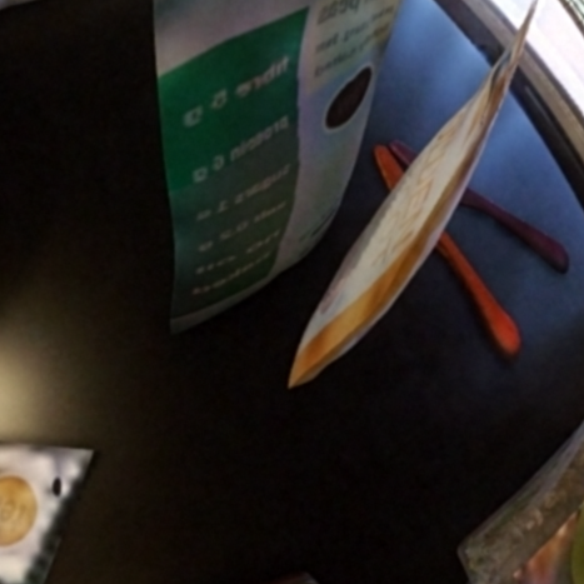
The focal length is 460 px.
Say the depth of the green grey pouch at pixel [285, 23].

Around 10.9 cm.

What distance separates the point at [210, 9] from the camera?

Around 8.7 cm.

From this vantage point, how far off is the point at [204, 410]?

Around 24.2 cm.

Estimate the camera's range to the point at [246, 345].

Around 26.0 cm.

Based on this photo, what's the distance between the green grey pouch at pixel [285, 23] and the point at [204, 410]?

Around 19.7 cm.

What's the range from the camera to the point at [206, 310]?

Around 24.2 cm.

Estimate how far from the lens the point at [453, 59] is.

Around 39.9 cm.

